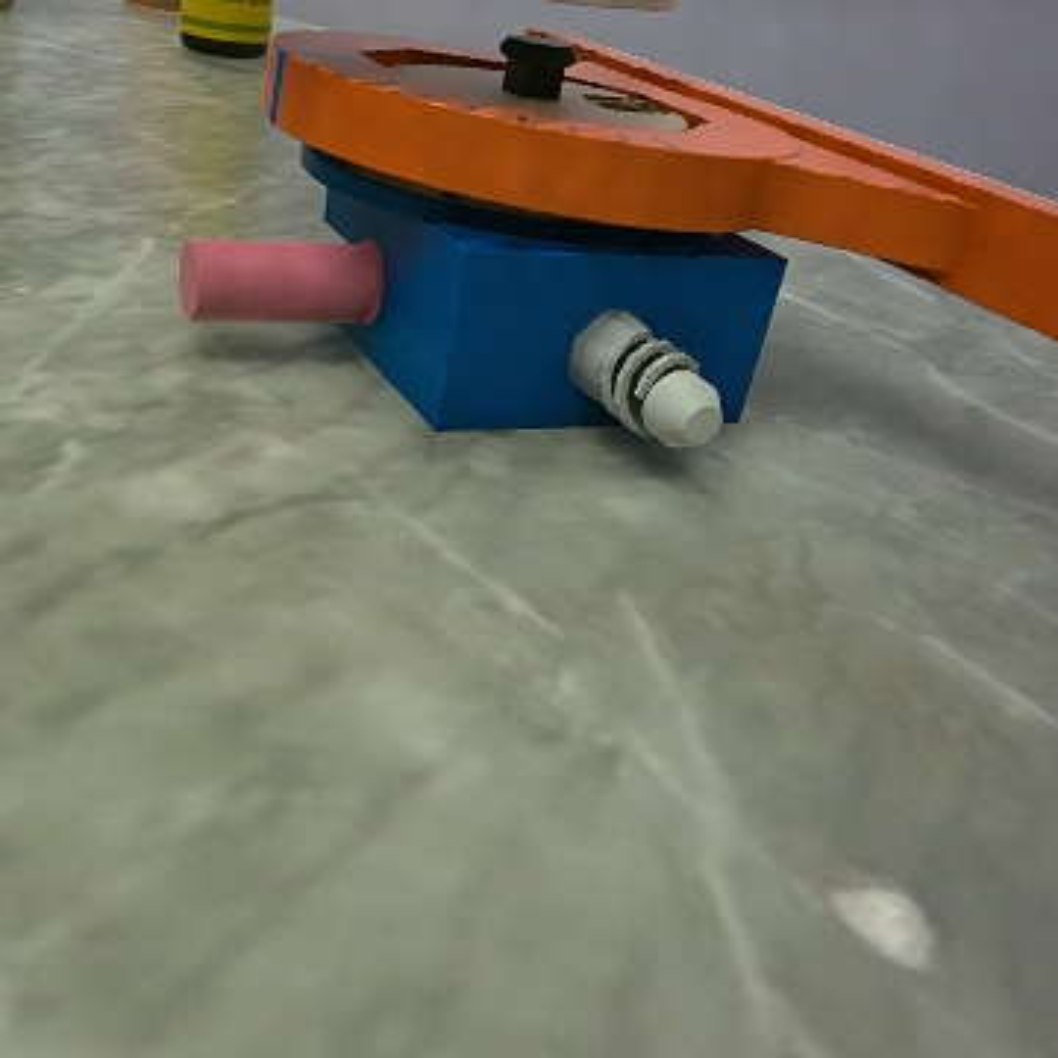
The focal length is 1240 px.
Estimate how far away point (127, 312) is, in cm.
23.0
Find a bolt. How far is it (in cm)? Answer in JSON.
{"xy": [653, 377], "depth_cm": 18.6}
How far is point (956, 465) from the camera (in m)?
0.217
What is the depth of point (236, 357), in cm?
21.8
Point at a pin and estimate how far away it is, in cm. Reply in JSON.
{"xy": [307, 265], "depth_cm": 21.1}
